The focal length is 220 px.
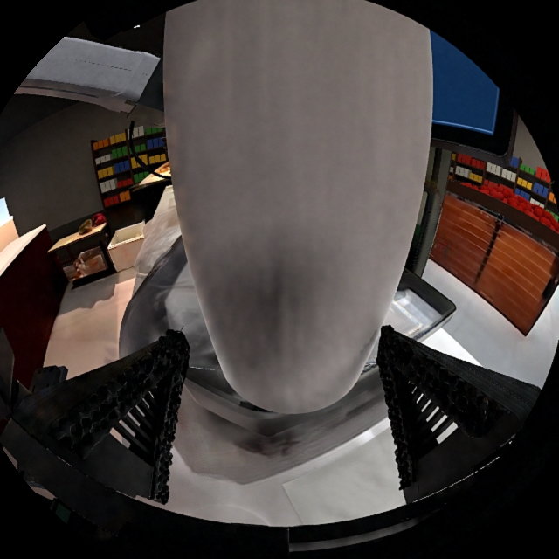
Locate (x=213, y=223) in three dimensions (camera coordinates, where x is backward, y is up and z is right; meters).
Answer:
(-0.062, 0.016, -0.019)

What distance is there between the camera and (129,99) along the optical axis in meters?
0.118

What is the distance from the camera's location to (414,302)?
215 mm

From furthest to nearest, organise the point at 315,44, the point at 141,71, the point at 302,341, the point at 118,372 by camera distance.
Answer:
the point at 141,71 > the point at 302,341 > the point at 118,372 > the point at 315,44

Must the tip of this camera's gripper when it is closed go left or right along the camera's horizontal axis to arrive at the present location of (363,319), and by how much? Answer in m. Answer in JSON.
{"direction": "right", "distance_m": 0.031}

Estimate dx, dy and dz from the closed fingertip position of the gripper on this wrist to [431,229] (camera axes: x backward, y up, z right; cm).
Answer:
(-20.4, 11.1, 24.9)

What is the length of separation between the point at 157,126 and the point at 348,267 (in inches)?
10.37

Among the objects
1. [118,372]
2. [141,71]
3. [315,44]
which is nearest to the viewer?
[315,44]

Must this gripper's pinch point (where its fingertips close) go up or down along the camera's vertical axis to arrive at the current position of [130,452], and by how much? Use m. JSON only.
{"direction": "down", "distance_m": 0.027}

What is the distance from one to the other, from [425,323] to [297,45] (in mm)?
234

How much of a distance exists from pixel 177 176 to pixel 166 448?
105mm

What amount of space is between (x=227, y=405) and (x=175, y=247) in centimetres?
26.4

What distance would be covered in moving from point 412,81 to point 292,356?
0.340 feet

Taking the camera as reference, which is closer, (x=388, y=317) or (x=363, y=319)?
(x=363, y=319)

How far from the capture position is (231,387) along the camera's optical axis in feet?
0.474

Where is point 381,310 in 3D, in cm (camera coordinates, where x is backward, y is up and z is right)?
(-8.6, -1.3, 4.3)

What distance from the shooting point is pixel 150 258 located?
0.541 m

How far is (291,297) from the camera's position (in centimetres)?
6.9

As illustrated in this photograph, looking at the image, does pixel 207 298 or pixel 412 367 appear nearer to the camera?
pixel 412 367

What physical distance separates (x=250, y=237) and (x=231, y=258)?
0.011 metres

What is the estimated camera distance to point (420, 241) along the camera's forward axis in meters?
0.313

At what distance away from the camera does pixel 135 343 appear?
0.574 ft

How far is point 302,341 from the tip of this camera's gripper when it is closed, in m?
0.020

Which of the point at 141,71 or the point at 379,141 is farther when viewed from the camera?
the point at 141,71

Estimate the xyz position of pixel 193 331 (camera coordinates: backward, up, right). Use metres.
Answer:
(-0.185, -0.046, -0.076)

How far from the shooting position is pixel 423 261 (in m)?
0.339

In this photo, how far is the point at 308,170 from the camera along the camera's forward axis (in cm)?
4.7
